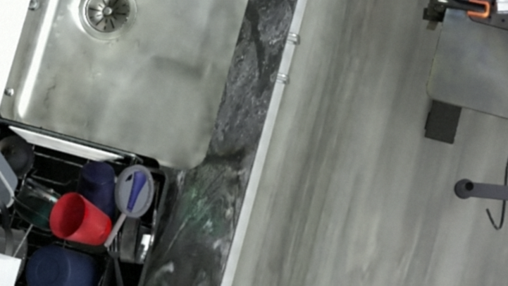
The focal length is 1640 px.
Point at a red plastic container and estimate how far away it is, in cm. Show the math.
Location: (90, 220)
Edge pixels: (51, 212), (111, 224)
Apparent size = √((111 - 51)² + (224 - 212)²) = 61 px
True size ≈ 10.3 cm
Depth = focal length × true size / apparent size = 1640 × 10.3 / 61 = 276.9 cm
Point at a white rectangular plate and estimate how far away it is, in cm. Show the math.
Location: (39, 138)
Edge pixels: (17, 133), (112, 159)
Apparent size = √((112 - 17)² + (159 - 133)²) = 98 px
True size ≈ 17.5 cm
Depth = focal length × true size / apparent size = 1640 × 17.5 / 98 = 292.9 cm
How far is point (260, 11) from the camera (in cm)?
301.2
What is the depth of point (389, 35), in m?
3.870
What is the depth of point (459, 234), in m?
3.790
